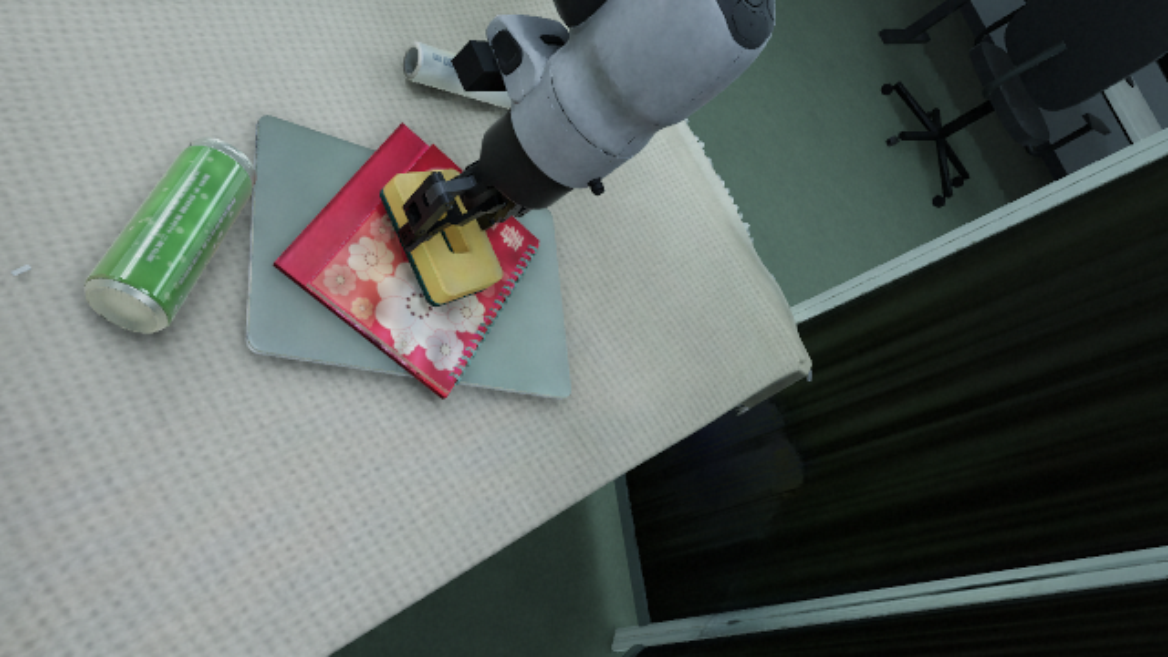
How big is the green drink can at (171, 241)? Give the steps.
Real size ≈ 15.1 cm
Edge pixels: (112, 322), (238, 150)
Apparent size = √((238 − 112)² + (322 − 150)²) = 213 px
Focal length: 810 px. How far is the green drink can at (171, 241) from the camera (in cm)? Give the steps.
Distance from the camera = focal length × real size ÷ apparent size = 810 × 15.1 ÷ 213 = 57.4 cm
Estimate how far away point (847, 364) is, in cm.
131.1
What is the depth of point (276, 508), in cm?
57.1
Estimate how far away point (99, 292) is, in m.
0.520
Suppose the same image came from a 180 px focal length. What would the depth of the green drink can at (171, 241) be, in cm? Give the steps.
Distance from the camera = focal length × real size ÷ apparent size = 180 × 15.1 ÷ 213 = 12.8 cm
